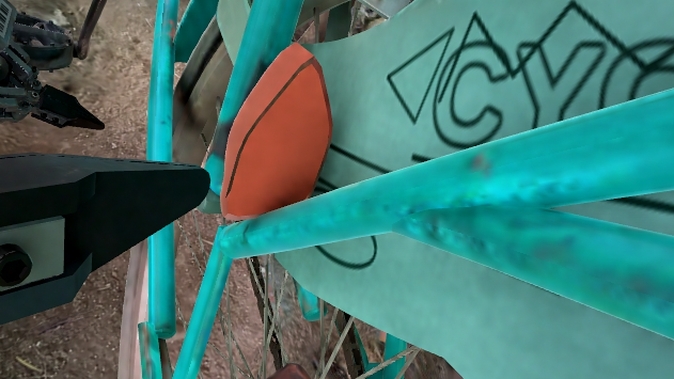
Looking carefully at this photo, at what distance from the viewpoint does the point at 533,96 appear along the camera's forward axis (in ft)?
0.466

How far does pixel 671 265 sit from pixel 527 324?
0.063m

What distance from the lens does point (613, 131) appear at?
0.282 feet

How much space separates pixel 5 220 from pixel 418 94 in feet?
0.436

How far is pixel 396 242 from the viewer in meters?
0.173

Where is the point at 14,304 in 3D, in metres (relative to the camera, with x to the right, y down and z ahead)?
(-0.045, 0.016, 0.071)

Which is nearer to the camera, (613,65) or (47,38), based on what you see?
(613,65)

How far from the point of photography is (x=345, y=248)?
193 millimetres

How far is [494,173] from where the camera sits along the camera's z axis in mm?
106

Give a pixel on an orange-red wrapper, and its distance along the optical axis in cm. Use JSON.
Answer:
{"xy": [288, 114], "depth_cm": 18.1}

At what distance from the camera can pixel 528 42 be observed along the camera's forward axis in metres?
0.146

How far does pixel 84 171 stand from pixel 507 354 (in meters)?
0.112

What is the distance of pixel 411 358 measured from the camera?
23.3cm

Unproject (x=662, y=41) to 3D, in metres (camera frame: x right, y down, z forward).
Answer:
(0.073, -0.033, 0.120)

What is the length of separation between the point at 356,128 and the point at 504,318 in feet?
0.292

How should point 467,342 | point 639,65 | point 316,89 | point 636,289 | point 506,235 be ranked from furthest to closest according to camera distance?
point 316,89 → point 467,342 → point 639,65 → point 506,235 → point 636,289

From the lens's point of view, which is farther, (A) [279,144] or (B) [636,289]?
(A) [279,144]

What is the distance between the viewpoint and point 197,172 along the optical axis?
0.335ft
